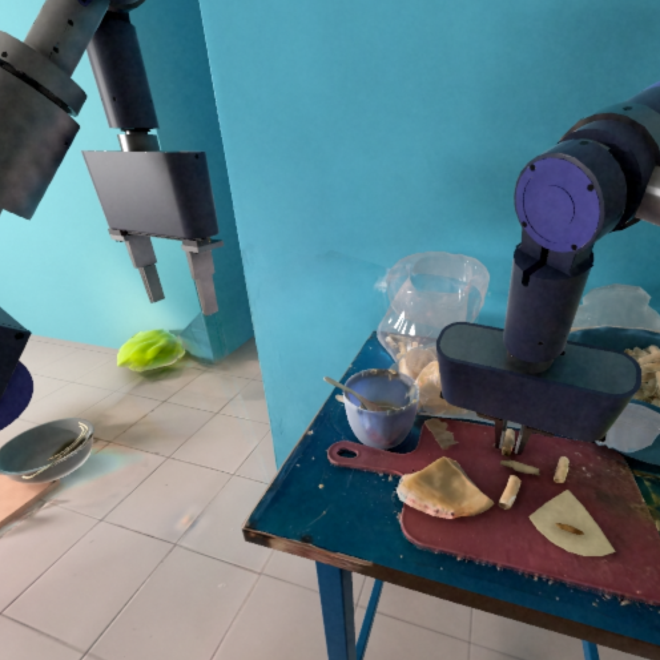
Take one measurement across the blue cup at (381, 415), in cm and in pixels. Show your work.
Physical size ~ 10.7 cm
Edges: (381, 368), (381, 449)
Size in pixels = 449 - 368 = 81 px
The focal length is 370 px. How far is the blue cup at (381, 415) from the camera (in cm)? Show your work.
Depth = focal length * physical size / size in pixels = 370 * 10.7 / 81 = 48.9 cm
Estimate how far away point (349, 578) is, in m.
0.501
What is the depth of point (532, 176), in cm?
20.6
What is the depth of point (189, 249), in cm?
41.2
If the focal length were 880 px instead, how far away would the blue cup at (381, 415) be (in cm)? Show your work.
Depth = focal length * physical size / size in pixels = 880 * 10.7 / 81 = 116.2 cm
